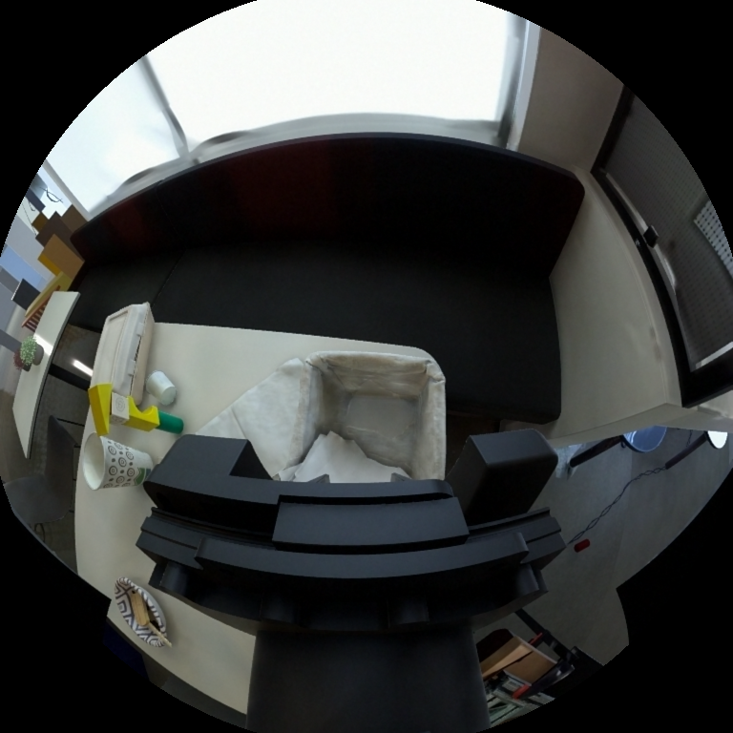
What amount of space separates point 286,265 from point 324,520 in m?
0.86

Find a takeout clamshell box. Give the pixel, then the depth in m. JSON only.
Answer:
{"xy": [120, 349], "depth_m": 0.326}

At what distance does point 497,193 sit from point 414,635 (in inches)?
30.45

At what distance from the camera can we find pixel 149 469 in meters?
0.31

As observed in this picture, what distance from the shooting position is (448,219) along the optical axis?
2.090ft

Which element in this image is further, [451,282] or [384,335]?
[451,282]

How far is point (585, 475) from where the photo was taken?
2.749 feet

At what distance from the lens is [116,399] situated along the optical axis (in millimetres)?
217

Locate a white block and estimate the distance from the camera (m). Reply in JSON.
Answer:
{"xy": [117, 400], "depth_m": 0.218}

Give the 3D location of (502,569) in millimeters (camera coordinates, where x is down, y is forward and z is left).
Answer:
(32, 29, -21)

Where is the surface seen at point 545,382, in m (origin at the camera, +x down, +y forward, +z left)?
(0.041, 0.576, -0.466)

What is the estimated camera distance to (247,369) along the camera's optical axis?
37.3cm

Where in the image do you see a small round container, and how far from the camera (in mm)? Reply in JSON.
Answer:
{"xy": [153, 383], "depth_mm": 334}

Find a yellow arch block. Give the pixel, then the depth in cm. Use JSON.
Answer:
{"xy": [136, 416], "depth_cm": 24.6}

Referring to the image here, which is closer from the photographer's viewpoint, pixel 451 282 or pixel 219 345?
pixel 219 345

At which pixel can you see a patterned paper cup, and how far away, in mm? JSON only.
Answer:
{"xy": [106, 455], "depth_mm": 225}

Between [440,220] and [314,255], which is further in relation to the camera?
[314,255]

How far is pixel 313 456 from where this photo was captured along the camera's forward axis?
244mm

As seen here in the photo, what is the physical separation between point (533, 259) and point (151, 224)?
1.54m

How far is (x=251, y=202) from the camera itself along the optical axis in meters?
0.69

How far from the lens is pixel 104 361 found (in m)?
0.33

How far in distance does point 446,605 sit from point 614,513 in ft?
5.05
